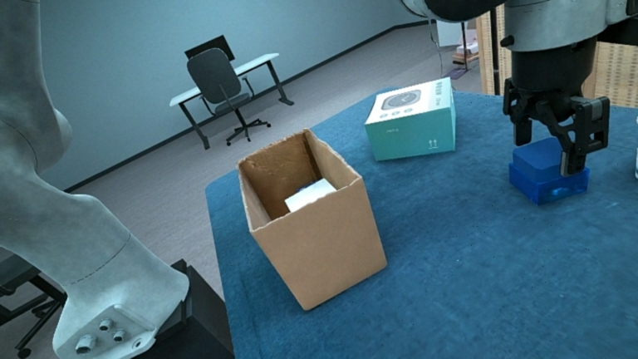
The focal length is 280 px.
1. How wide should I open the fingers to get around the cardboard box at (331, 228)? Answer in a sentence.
Width-wise, the cardboard box at (331, 228) comes in at 14.1 cm.
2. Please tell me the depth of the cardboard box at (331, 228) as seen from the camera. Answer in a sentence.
The distance from the camera to the cardboard box at (331, 228) is 34.7 cm.
